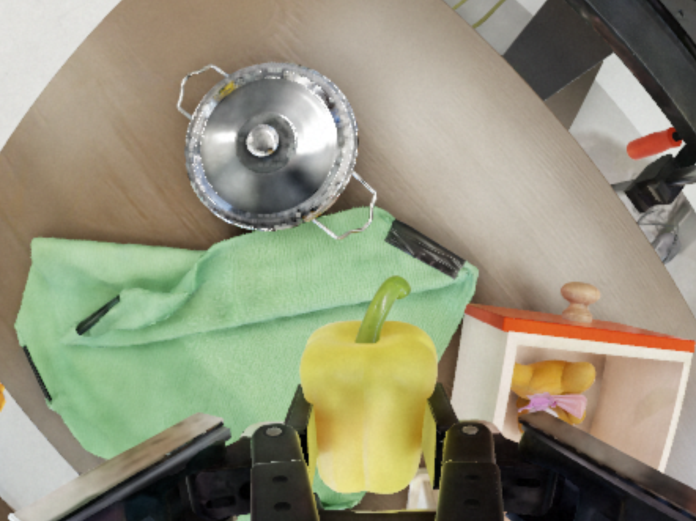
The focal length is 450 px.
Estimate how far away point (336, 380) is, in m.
0.131
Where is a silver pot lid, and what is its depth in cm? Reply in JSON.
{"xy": [263, 147], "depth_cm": 22.8}
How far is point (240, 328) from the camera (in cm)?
28.2
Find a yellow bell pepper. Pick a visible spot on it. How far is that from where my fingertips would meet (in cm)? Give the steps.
Where the fingertips would meet: at (369, 407), depth ≈ 15.8 cm
Yellow bell pepper: at (353, 373), depth ≈ 13.2 cm
Ahead = object depth − fingertip depth = 13.2 − 15.8 = -2.6 cm
Right of the fingertips ≈ -0.5 cm
Down from the fingertips ≈ -1.6 cm
Total distance = √(ahead² + right² + down²) = √((-2.6)² + (-0.5)² + (-1.6)²) = 3.1 cm
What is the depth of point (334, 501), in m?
0.303
